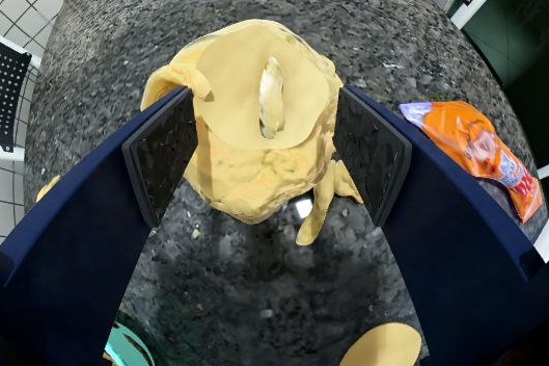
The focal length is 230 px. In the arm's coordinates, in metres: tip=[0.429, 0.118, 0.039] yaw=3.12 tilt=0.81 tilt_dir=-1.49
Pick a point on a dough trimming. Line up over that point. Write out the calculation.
Dough trimming: pixel (320, 204)
Where the gripper would land: (272, 145)
Gap right in the picture ~ 0.031 m
Gap up in the picture ~ -0.030 m
Picture right, in the arm's axes = (cos(yaw), sin(yaw)) = (cos(3.12), sin(3.12)) = (-1.000, 0.022)
Picture up, in the arm's axes = (-sin(yaw), cos(yaw)) = (-0.022, -1.000)
Move = gap right * picture right + gap up * picture up = 0.031 * (-1.000, 0.022) + (-0.030) * (-0.022, -1.000) = (-0.030, 0.031) m
New position = tip + move = (0.429, 0.118) + (-0.030, 0.031) = (0.399, 0.149) m
Length of the move = sqrt((-0.030)**2 + 0.031**2) = 0.043 m
Already lined up (within 0.02 m)? 0.043 >= 0.02, so no
